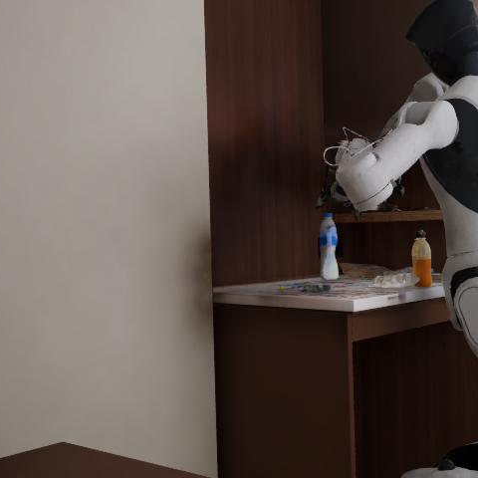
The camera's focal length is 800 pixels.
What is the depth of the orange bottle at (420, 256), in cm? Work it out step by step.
True span ≈ 14.5 cm
Opposite edges: (420, 238), (422, 286)
Apparent span = √((422 - 420)² + (286 - 238)²) = 48 px
Distance = focal length × true span / apparent span = 800 × 14.5 / 48 = 241.7 cm
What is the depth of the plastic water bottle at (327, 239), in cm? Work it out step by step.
True span ≈ 21.8 cm
Opposite edges: (327, 217), (329, 279)
Apparent span = √((329 - 327)² + (279 - 217)²) = 62 px
Distance = focal length × true span / apparent span = 800 × 21.8 / 62 = 281.3 cm
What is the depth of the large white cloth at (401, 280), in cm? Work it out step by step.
True span ≈ 15.2 cm
Opposite edges: (371, 284), (419, 278)
Apparent span = √((419 - 371)² + (284 - 278)²) = 48 px
Distance = focal length × true span / apparent span = 800 × 15.2 / 48 = 253.3 cm
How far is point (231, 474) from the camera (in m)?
2.366
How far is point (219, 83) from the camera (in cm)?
254.8
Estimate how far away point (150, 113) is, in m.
2.180
